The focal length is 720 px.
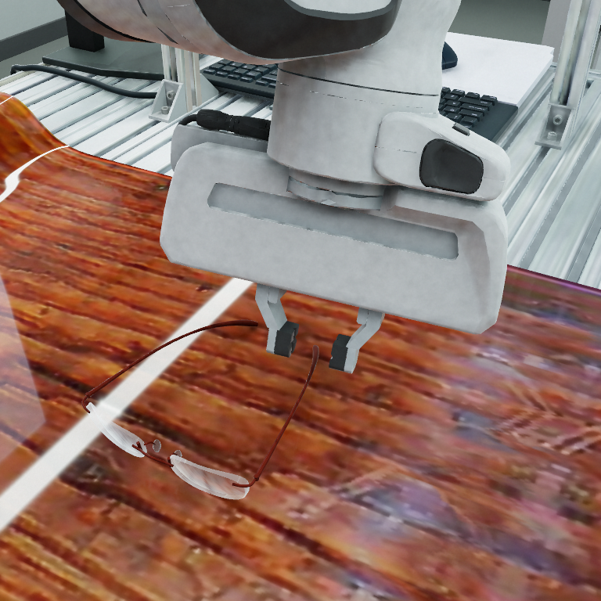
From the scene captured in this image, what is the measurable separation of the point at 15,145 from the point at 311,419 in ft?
1.483

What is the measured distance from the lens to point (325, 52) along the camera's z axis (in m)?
0.316

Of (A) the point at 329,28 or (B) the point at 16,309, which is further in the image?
(B) the point at 16,309

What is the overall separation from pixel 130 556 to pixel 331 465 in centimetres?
12.4

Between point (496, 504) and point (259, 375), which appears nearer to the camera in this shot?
point (496, 504)

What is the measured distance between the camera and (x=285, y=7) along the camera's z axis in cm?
27.7

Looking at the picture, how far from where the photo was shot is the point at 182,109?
0.827m

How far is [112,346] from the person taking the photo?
0.511 meters

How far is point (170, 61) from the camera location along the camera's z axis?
2.655ft

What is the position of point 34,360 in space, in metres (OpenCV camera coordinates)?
(-0.183, 0.041, 0.498)

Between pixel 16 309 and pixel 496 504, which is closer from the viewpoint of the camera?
pixel 496 504

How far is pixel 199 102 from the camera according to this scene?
851 millimetres

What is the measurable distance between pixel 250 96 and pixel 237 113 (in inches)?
1.52

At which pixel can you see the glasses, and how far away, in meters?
[225, 480], 0.391 meters

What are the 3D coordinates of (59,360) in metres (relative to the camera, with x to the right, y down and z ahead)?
(-0.166, 0.041, 0.499)

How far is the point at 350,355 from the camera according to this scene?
43.0cm

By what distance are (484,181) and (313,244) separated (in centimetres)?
10.0

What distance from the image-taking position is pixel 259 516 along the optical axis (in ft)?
1.311
